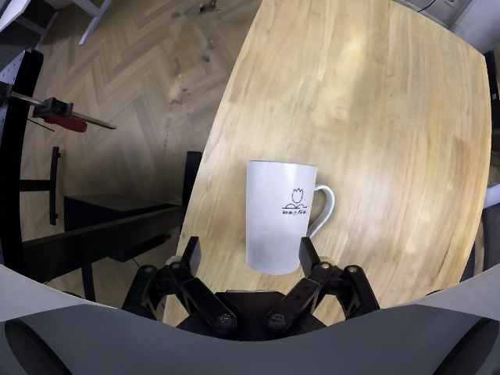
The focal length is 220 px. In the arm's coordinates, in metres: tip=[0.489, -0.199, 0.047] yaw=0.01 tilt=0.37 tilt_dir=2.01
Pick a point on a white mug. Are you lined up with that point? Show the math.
White mug: at (266, 207)
Spot straight below the gripper: (256, 229)
Offset right in the image ≈ 0.011 m
Offset up in the image ≈ 0.025 m
Image right, in the arm's axes = (cos(yaw), sin(yaw)) = (cos(0.01), sin(0.01)) = (1.000, 0.010)
Image up, in the arm's axes = (-sin(yaw), cos(yaw)) = (-0.010, 1.000)
Move = offset right × image right + offset up × image up = 0.011 × (1.000, 0.010) + 0.025 × (-0.010, 1.000) = (0.011, 0.025) m
Goal = tip + move = (0.489, -0.199) + (0.011, 0.025) = (0.500, -0.174) m
Distance to move = √(0.011² + 0.025²) = 0.027 m
Lined up (within 0.02 m)? 0.027 ≥ 0.02, so no
